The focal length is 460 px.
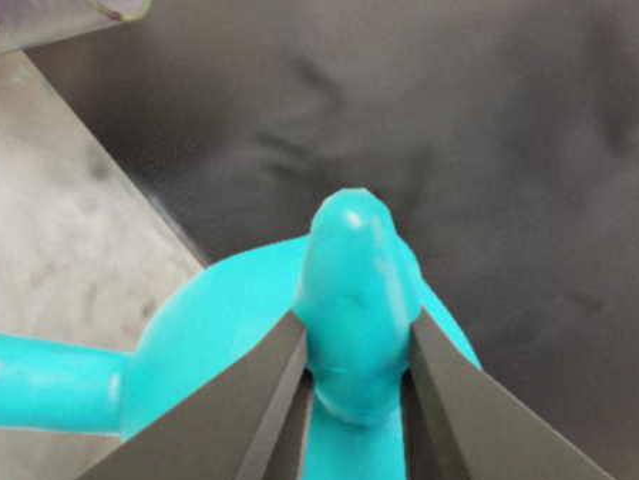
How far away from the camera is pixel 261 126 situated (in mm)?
308

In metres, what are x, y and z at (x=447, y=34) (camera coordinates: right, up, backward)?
(0.079, 0.127, -0.274)

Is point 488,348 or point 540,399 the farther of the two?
point 540,399

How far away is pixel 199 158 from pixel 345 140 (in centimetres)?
9.9

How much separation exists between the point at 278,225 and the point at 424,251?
0.401 feet

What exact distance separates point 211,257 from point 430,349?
31.0 cm

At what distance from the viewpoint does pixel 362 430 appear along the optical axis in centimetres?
13.5

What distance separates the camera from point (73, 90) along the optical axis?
29.2 centimetres

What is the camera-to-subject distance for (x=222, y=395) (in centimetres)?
6.8

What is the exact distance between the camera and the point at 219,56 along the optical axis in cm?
28.1

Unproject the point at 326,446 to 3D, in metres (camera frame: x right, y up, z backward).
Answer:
(0.003, -0.058, -0.133)

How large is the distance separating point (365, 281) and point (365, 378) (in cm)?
2.5

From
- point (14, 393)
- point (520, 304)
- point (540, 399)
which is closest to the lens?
point (14, 393)

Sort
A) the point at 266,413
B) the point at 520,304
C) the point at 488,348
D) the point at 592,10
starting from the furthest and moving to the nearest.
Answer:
the point at 488,348 → the point at 520,304 → the point at 592,10 → the point at 266,413

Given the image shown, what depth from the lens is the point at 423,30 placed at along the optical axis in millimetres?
272

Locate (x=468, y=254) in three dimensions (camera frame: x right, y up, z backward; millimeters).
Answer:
(128, -12, -381)

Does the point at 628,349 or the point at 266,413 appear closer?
the point at 266,413

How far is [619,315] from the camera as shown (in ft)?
1.43

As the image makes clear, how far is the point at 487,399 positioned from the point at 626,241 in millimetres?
399

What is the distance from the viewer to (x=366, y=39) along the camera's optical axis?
0.902 feet

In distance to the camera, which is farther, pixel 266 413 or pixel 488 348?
pixel 488 348

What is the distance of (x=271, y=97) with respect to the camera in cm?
29.6

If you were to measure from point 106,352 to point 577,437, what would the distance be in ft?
2.01
